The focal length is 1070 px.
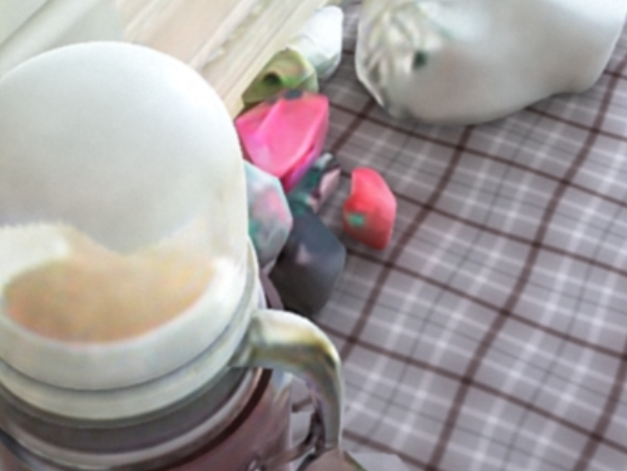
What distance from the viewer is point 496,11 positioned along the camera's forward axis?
2.469ft

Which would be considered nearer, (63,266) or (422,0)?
(63,266)

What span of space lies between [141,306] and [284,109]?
534mm

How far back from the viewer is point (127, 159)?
20.7 cm

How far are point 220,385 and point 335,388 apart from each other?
29 millimetres

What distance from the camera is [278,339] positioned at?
0.821 ft

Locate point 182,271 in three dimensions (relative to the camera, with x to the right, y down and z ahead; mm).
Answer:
(-27, 7, 217)

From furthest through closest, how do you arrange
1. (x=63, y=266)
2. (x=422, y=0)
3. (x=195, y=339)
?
(x=422, y=0), (x=195, y=339), (x=63, y=266)

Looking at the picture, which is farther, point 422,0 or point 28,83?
point 422,0

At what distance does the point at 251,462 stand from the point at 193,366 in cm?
3.8

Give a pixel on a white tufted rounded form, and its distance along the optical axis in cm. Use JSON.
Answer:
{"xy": [471, 33], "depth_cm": 74.4}

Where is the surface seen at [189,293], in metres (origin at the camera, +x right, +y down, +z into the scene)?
(-0.026, 0.012, 0.223)

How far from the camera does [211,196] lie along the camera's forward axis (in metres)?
0.217

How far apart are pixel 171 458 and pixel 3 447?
4.1 cm

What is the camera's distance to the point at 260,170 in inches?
26.34

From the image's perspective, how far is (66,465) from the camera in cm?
25.0

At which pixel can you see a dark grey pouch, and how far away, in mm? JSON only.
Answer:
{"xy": [306, 278], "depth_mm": 654}

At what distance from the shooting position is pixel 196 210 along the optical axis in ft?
0.701

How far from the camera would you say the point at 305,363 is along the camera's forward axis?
0.250 m
